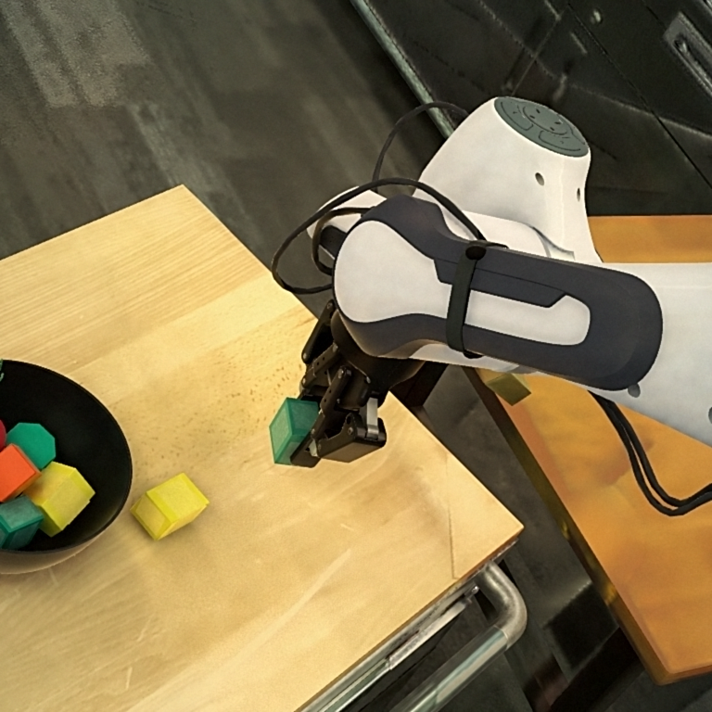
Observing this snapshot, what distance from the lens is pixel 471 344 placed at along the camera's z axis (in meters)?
0.870

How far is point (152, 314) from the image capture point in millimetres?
1341

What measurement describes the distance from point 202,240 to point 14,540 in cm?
40.8

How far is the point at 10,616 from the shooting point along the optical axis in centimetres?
110.0

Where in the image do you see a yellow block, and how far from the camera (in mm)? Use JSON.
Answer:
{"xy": [65, 486], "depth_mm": 1130}

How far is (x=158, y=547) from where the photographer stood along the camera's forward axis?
1.187 metres

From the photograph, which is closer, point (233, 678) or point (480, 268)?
point (480, 268)

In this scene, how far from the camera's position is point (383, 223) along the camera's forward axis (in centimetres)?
93.0

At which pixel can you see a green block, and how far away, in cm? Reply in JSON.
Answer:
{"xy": [282, 438], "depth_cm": 120.8}

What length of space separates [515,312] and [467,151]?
0.194 metres

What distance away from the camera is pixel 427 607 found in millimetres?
1264

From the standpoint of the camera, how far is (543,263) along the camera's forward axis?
83.6 cm

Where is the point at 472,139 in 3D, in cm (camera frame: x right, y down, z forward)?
(7.5, -13.9, 100.2)

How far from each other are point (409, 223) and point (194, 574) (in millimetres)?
392

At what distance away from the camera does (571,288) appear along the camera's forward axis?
0.816 m

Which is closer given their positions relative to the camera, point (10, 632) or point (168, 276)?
point (10, 632)

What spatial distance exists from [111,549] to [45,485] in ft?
0.249

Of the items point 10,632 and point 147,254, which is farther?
point 147,254

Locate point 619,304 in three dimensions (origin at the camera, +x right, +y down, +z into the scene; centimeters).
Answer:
(13.4, -2.6, 79.5)
